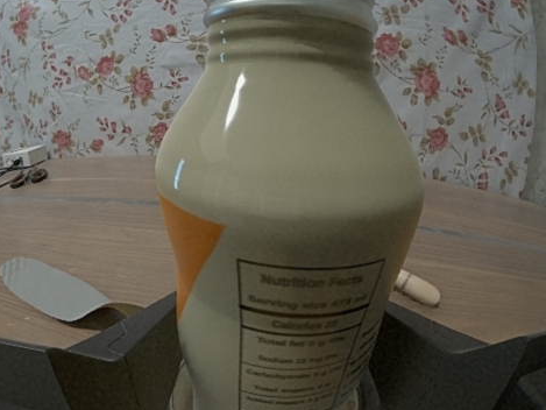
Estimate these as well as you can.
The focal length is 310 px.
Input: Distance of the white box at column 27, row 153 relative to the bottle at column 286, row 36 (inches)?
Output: 34.5 inches
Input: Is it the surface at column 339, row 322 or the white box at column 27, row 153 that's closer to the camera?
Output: The surface at column 339, row 322
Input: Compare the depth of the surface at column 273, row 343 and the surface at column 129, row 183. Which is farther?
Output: The surface at column 129, row 183
